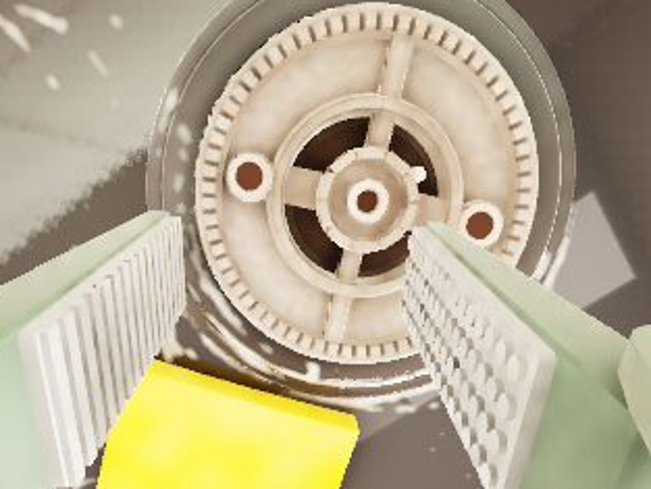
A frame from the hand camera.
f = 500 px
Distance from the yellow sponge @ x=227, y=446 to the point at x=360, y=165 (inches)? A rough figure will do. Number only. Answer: 6
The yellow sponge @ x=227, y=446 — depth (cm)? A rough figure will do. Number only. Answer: 23
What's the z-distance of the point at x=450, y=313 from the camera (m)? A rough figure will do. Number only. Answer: 0.08
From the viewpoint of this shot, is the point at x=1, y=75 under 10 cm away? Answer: no
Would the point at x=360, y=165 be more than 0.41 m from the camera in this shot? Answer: no
